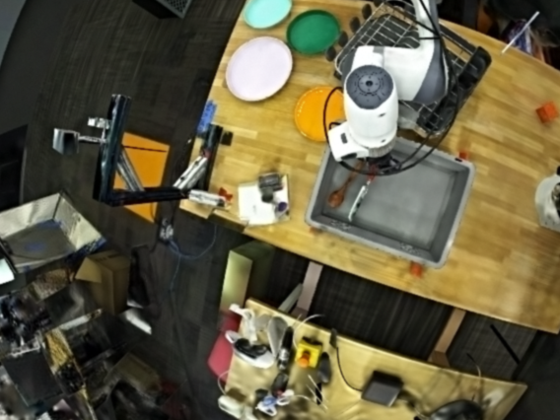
### Compute the depth of the pale plate at pixel column 252, row 77 in camera coordinates. (Unit: centimetres)
89.0 centimeters

### Compute the depth of the point at column 176, row 207 in camera coordinates. (Unit: centimetres)
192.1 centimeters

### Compute the depth of the light blue plate at pixel column 261, row 17 in camera coordinates. (Unit: centimetres)
86.6 centimeters

### Compute the depth of the green plate at pixel column 307, row 37 in camera coordinates. (Unit: centimetres)
81.8 centimeters

### Compute the depth of the white paper at pixel column 256, row 202 in camera coordinates. (Unit: centimetres)
91.3 centimeters

